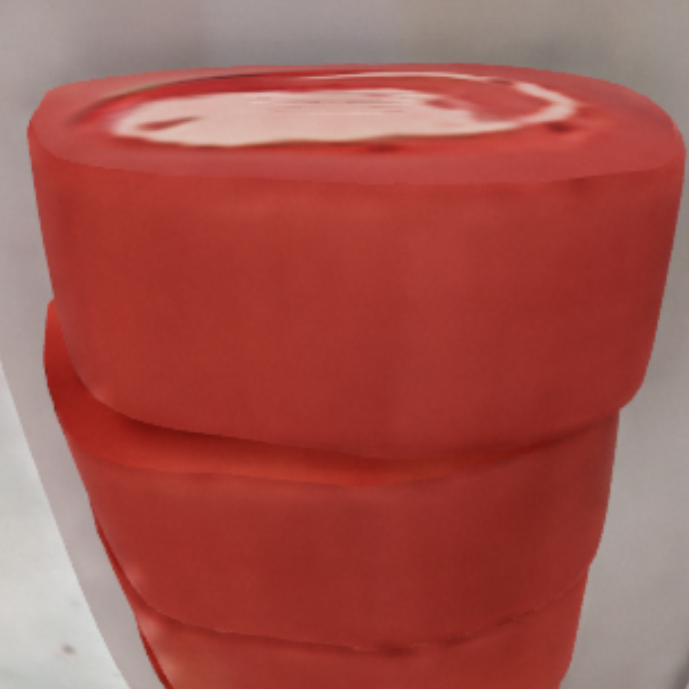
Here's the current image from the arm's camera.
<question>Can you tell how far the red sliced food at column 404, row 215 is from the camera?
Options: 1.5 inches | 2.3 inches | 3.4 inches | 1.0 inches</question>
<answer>2.3 inches</answer>
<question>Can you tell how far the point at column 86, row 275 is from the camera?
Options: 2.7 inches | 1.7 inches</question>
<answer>2.7 inches</answer>
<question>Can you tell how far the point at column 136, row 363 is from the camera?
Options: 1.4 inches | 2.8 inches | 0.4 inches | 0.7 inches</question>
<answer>2.8 inches</answer>
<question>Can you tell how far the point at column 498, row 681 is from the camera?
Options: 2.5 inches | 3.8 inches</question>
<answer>3.8 inches</answer>
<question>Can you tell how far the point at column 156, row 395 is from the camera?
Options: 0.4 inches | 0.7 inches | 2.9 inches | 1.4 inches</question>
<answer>2.9 inches</answer>
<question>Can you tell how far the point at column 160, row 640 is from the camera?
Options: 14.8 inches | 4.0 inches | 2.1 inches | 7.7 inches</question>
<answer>4.0 inches</answer>
